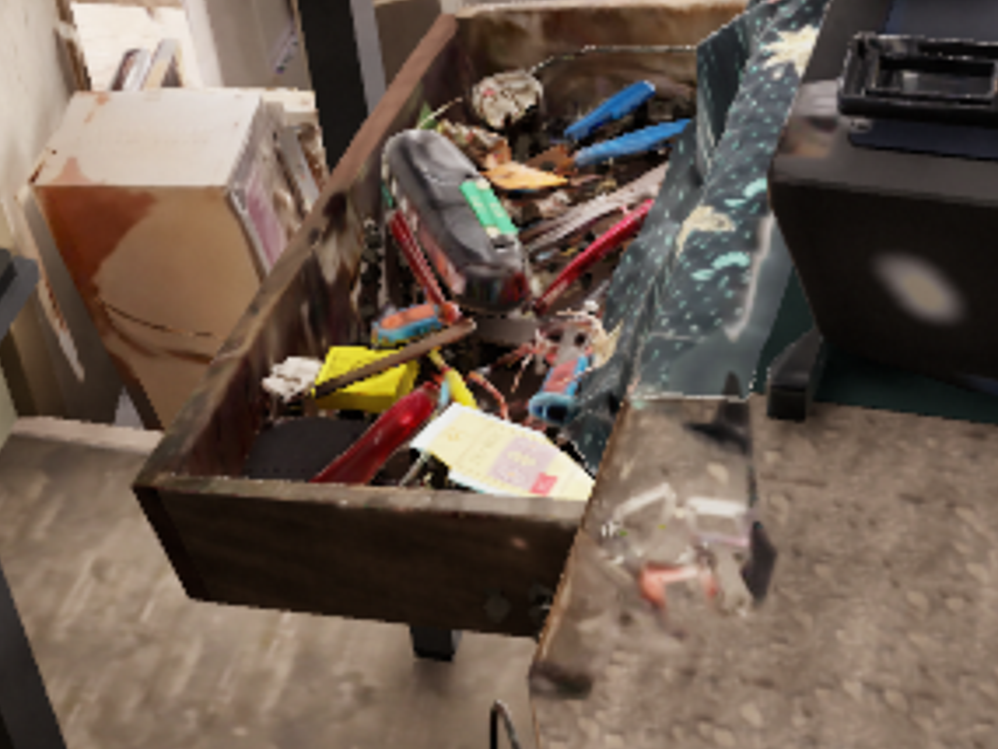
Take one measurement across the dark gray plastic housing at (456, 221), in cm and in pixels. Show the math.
Real span: about 5.2 cm
Opposite edges: (420, 245), (496, 197)
Apparent span = sqrt((496 - 420)^2 + (245 - 197)^2) = 90 px
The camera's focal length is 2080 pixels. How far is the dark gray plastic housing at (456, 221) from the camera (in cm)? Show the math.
Distance from the camera = focal length * real span / apparent span = 2080 * 5.2 / 90 = 120.2 cm
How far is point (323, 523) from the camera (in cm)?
106.0
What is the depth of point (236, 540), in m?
1.10
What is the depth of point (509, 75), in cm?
138.0
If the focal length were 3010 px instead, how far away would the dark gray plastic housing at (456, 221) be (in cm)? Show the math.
Distance from the camera = focal length * real span / apparent span = 3010 * 5.2 / 90 = 173.9 cm
